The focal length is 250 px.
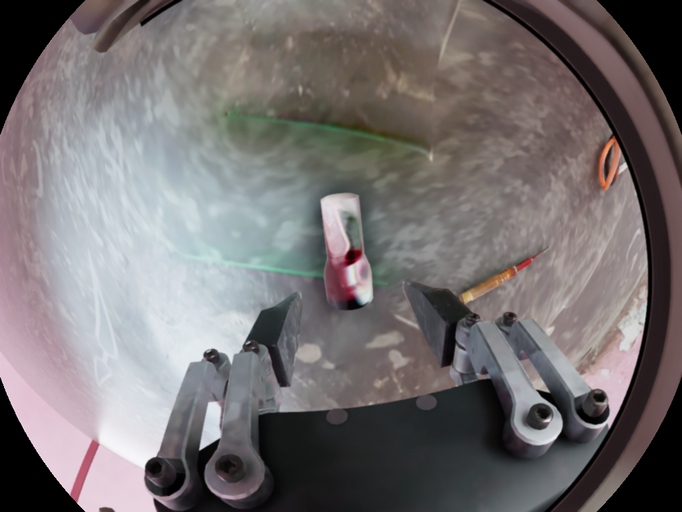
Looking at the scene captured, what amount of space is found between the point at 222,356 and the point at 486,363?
2.97 inches

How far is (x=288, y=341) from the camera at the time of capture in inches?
3.59

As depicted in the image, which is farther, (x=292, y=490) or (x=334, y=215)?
(x=334, y=215)

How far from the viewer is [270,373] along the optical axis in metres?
0.07

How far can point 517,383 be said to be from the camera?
1.45 inches

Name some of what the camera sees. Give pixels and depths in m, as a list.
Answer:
- flashlight (351, 284): 0.167 m
- scissors (609, 176): 0.142 m

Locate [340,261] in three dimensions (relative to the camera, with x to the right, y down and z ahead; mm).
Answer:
(-1, 3, 166)

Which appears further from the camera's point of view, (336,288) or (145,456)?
(145,456)

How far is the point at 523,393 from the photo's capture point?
3.4cm

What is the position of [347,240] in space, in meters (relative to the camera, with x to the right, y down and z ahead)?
(0.004, -0.010, 0.160)

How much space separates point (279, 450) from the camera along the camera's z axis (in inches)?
1.46

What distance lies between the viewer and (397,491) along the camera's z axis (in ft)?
0.09

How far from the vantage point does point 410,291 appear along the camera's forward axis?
12.1 cm

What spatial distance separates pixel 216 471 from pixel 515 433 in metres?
0.05

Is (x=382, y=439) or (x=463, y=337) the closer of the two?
(x=382, y=439)

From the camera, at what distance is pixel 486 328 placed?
0.06 meters

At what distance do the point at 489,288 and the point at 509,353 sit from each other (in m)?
0.19

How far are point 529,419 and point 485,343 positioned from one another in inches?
1.03
